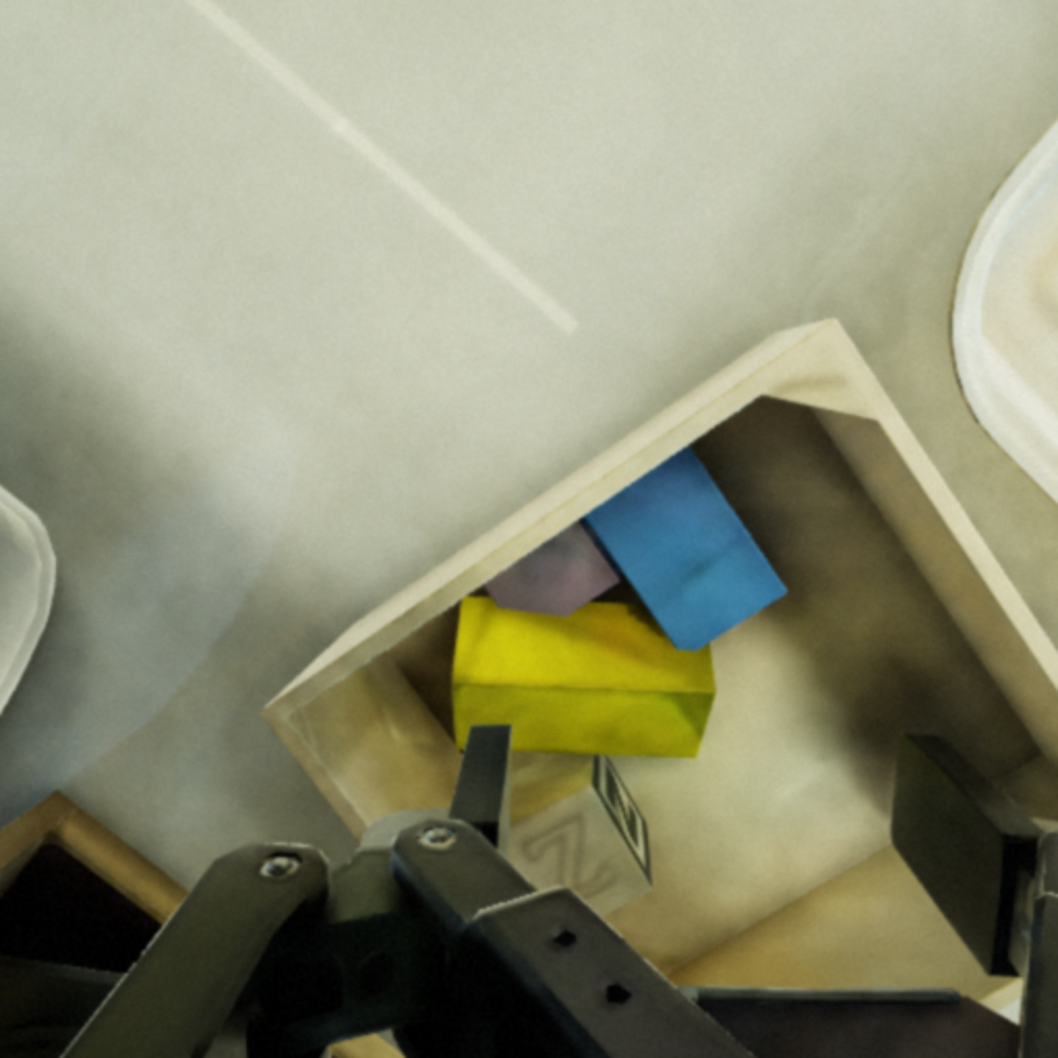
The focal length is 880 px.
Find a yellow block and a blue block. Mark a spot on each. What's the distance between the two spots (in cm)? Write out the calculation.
Yellow block: at (653, 696), depth ≈ 19.9 cm
Blue block: at (690, 603), depth ≈ 20.4 cm
Gap in the image plane ≈ 2.2 cm
Depth gap = 20.4 − 19.9 = 0.5 cm
Straight-line distance = √(gap in the image plane² + depth gap²) = √(2.2² + 0.5²) = 2.3 cm
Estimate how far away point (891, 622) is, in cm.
22.1
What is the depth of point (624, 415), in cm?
22.1
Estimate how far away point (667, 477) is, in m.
0.20
